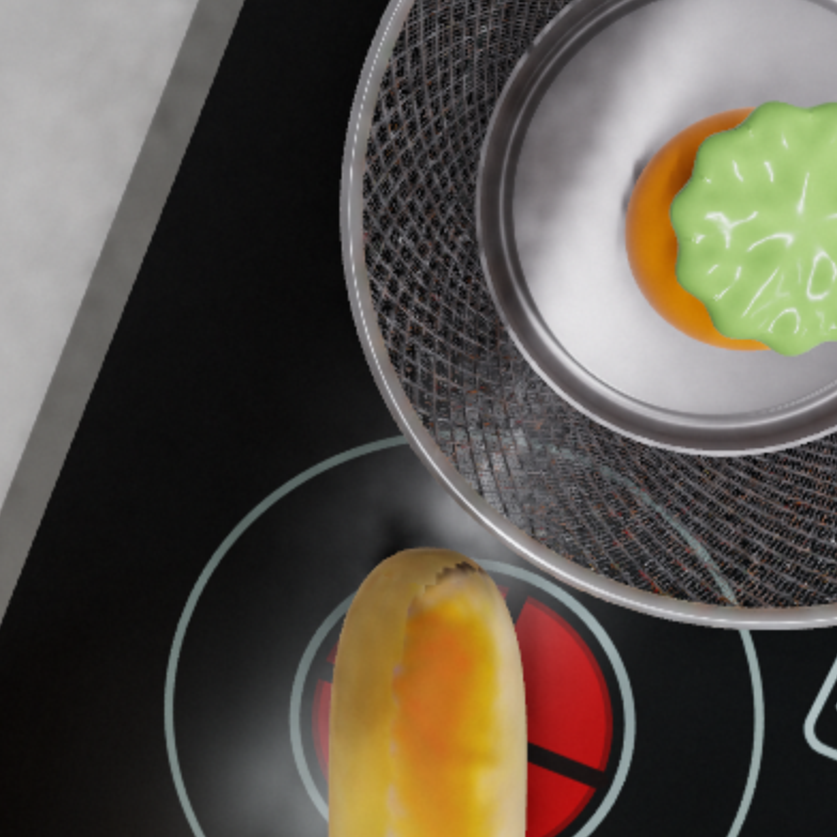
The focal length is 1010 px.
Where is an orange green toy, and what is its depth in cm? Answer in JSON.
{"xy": [754, 220], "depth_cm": 13.5}
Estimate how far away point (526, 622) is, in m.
0.199
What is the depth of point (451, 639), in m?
0.167
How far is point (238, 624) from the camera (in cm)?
20.0
